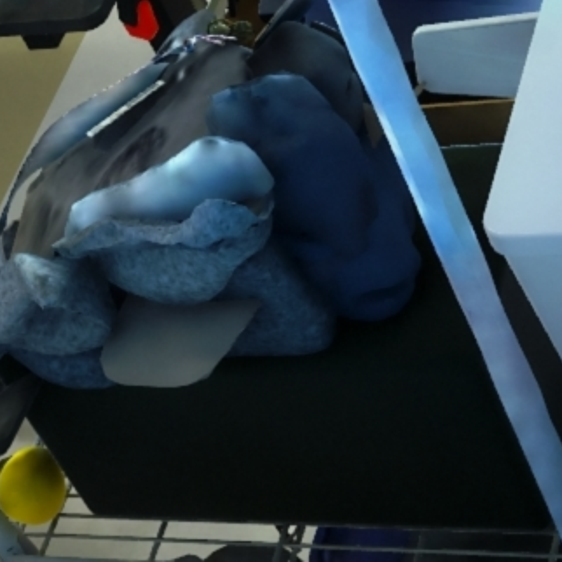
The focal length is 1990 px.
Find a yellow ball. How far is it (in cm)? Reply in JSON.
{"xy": [39, 501], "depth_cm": 160.0}
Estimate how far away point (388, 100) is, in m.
1.127
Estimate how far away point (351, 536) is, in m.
2.030
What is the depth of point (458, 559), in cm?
194.6
